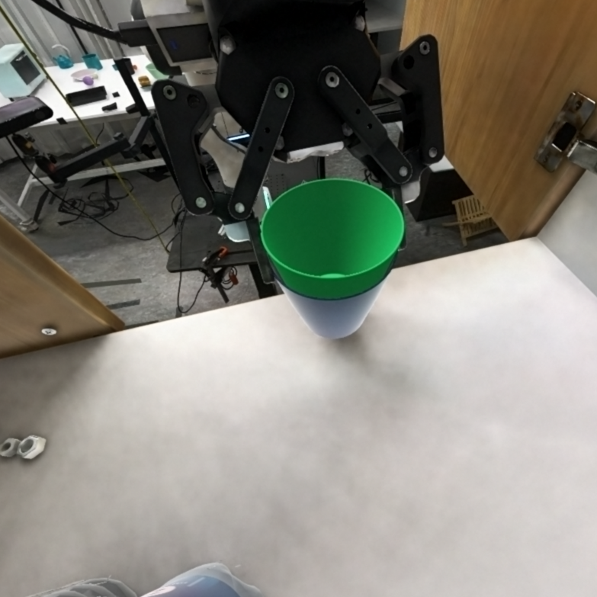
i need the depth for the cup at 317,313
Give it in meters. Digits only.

0.176

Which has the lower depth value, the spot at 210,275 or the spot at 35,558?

spot at 35,558

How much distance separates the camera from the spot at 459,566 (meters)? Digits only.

0.158

